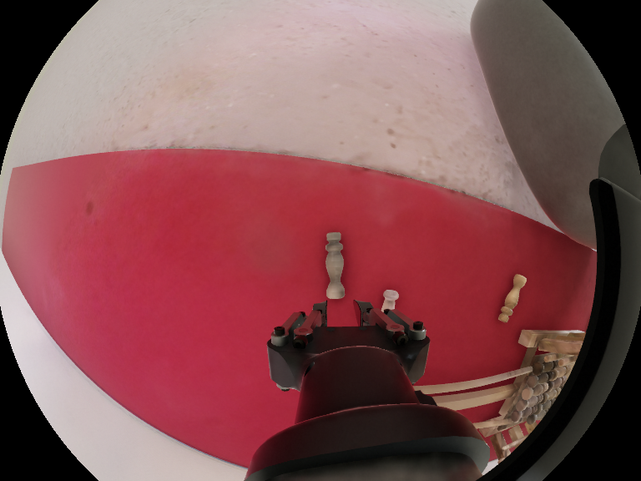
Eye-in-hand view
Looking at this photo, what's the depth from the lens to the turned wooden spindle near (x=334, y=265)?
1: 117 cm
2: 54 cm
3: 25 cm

3

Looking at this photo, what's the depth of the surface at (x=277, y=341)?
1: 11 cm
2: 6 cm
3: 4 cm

1

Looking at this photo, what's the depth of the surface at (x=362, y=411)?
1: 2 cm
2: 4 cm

2

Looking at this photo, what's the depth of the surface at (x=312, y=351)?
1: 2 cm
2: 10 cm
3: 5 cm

2

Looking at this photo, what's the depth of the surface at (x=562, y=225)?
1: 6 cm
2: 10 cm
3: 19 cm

3

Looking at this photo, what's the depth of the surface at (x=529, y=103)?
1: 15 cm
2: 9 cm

1

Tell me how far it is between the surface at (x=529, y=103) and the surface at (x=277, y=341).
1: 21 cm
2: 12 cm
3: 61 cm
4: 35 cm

4

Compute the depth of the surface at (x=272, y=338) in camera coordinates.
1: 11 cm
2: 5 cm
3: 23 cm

1

